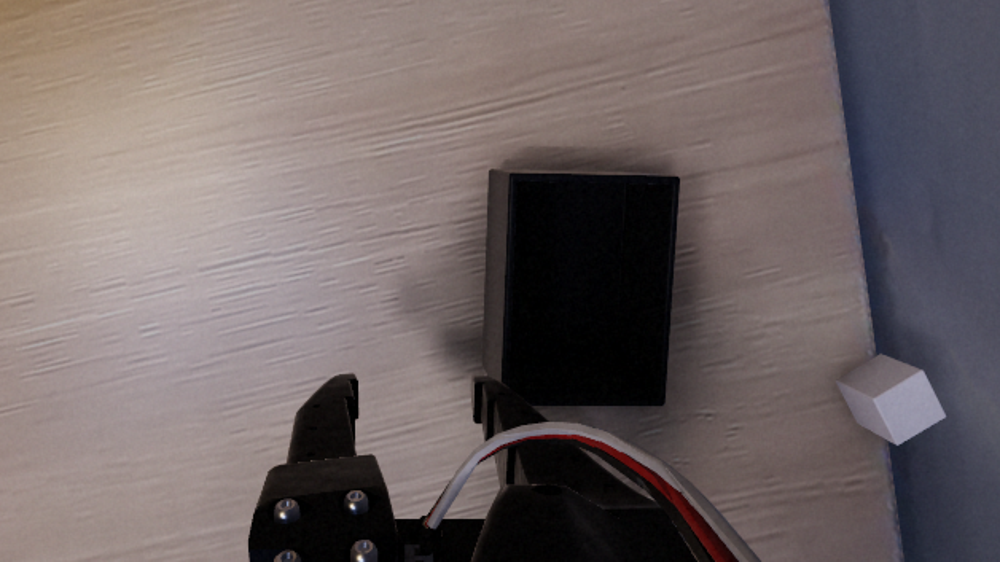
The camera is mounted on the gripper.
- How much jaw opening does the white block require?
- 2.9 centimeters
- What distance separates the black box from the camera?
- 22.7 centimeters
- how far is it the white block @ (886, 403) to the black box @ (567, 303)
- 11.1 centimeters
